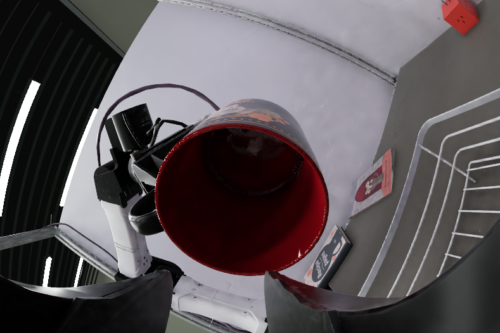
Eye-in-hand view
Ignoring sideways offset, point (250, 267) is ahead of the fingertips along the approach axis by 4.2 centimetres.
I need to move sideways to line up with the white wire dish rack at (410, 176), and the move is 22.8 centimetres to the right.
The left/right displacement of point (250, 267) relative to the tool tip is 1.9 centimetres to the right.
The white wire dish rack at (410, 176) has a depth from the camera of 25.6 centimetres.
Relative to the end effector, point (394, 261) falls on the right.
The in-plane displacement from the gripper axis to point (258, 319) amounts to 5.2 centimetres to the right and 33.6 centimetres down.
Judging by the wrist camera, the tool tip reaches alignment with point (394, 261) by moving down.
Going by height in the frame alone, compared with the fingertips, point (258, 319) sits lower.
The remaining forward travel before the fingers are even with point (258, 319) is 15.7 centimetres.
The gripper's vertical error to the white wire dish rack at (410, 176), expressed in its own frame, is 3.7 centimetres down.
